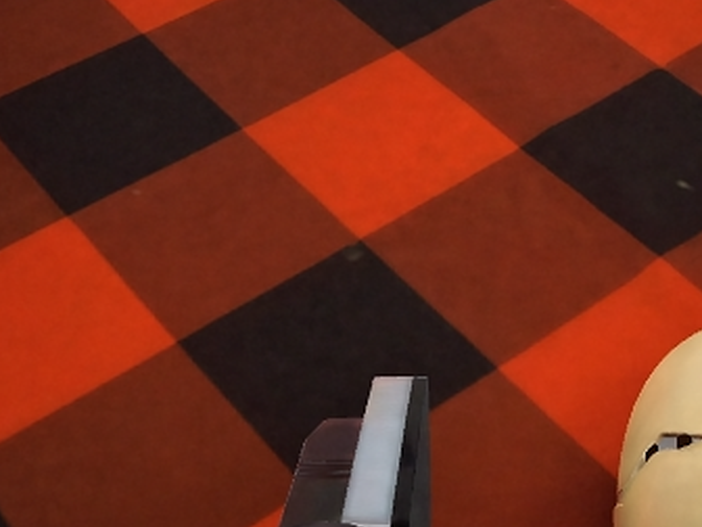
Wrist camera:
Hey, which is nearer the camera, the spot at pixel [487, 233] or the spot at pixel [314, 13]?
spot at pixel [487, 233]
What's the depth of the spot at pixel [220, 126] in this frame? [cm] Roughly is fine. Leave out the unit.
27
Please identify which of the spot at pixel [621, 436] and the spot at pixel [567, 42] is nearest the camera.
spot at pixel [621, 436]
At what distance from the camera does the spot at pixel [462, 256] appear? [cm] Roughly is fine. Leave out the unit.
24
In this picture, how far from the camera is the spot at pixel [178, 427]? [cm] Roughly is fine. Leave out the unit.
22
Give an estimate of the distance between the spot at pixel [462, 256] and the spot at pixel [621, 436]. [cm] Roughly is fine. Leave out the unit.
5
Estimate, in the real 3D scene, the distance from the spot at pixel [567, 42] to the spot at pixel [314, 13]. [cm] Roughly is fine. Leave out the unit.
6
